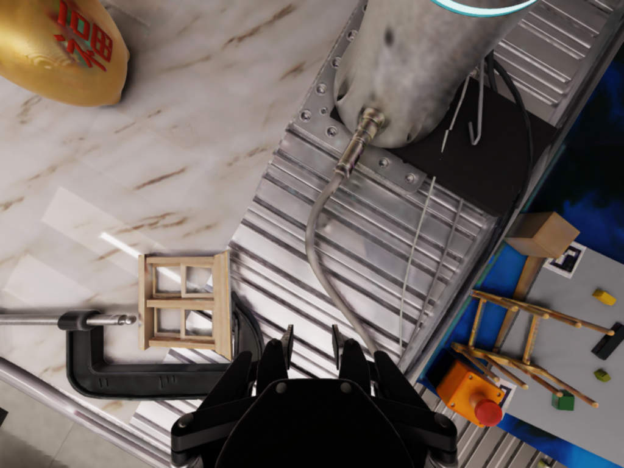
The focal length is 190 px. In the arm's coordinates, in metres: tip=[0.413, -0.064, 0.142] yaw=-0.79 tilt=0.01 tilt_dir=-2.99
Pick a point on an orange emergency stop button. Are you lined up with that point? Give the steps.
Orange emergency stop button: pixel (481, 411)
Spot straight below the gripper: (313, 295)
Gap right in the picture ≈ 0.270 m
Gap up in the picture ≈ -0.188 m
Picture right, in the arm's axes = (cos(yaw), sin(yaw)) = (cos(-0.79), sin(-0.79)) = (0.704, -0.710)
Picture up, in the arm's axes = (-sin(yaw), cos(yaw)) = (0.710, 0.704)
Move = gap right × picture right + gap up × picture up = 0.270 × (0.704, -0.710) + (-0.188) × (0.710, 0.704) = (0.057, -0.324) m
New position = tip + move = (0.413, -0.064) + (0.057, -0.324) = (0.470, -0.388) m
Length of the move = √(0.057² + (-0.324)²) = 0.329 m
Lined up (within 0.02 m)? 0.329 ≥ 0.02, so no
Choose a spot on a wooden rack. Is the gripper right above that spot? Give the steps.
Wooden rack: pixel (537, 312)
Spot straight below the gripper: (313, 295)
Gap right in the picture ≈ 0.370 m
Gap up in the picture ≈ -0.034 m
Picture right, in the arm's axes = (cos(yaw), sin(yaw)) = (cos(-0.79), sin(-0.79)) = (0.704, -0.710)
Picture up, in the arm's axes = (-sin(yaw), cos(yaw)) = (0.710, 0.704)
Move = gap right × picture right + gap up × picture up = 0.370 × (0.704, -0.710) + (-0.034) × (0.710, 0.704) = (0.236, -0.287) m
New position = tip + move = (0.413, -0.064) + (0.236, -0.287) = (0.649, -0.351) m
Length of the move = √(0.236² + (-0.287)²) = 0.372 m
Lined up (within 0.02 m)? 0.372 ≥ 0.02, so no
